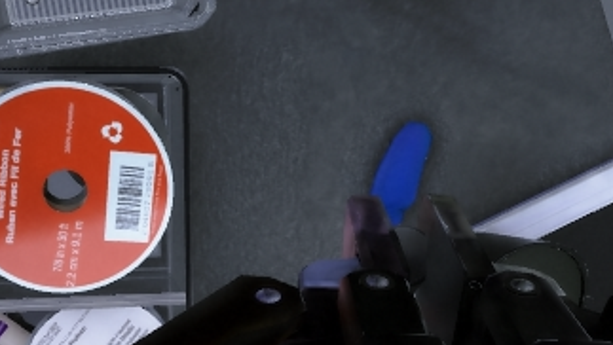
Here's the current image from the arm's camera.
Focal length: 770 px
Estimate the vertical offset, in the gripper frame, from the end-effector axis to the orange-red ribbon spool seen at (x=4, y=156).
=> 4.2 cm down
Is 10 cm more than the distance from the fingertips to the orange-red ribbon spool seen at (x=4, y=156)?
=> nope
